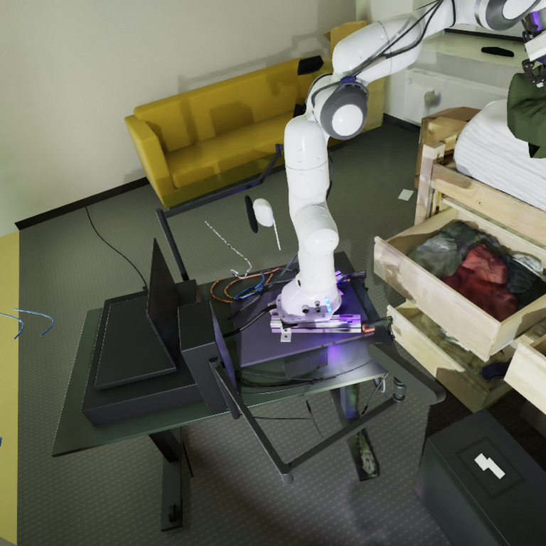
Prompt: i need the depth for the case at [200, 314]
[meters] No need to be exact. Answer in a sentence.
Response: The camera sees the case at [200, 314] at a depth of 1.1 m.

Prompt: Less than 0.59 m from the camera: is that where the laptop at [141, 319] is? Yes or no?
Response: no

Prompt: Need depth of pixel [165, 379] from the camera. [meters] No need to be exact. Answer in a sentence.
Response: Pixel [165, 379] has a depth from the camera of 1.2 m.

Prompt: Now determine: pixel [465, 228] or pixel [532, 111], which is farther from the camera? Answer in a sentence.
Response: Of pixel [465, 228] and pixel [532, 111], the one sitting further away is pixel [465, 228].

Prompt: Need depth of pixel [215, 309] from the camera. [meters] No need to be exact. Answer in a sentence.
Response: Pixel [215, 309] sits 1.5 m from the camera.

Prompt: For my depth test, please say which of pixel [342, 375] and pixel [258, 409] is the farther object. Answer in a sentence.
Response: Seen from the camera, of pixel [342, 375] and pixel [258, 409] the further one is pixel [258, 409].

Prompt: Camera distance of pixel [296, 127] in meters? No need to be exact. Answer in a sentence.
Response: The camera is separated from pixel [296, 127] by 0.9 m.

